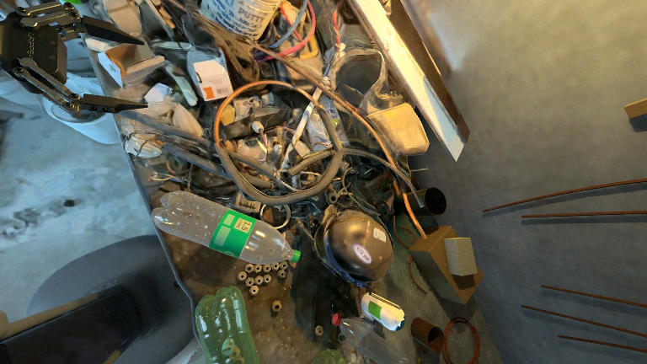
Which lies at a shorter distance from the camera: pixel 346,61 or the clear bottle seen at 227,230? The clear bottle seen at 227,230.
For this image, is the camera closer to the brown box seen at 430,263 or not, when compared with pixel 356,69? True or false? False.
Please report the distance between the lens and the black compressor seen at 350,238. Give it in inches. 18.7 inches.
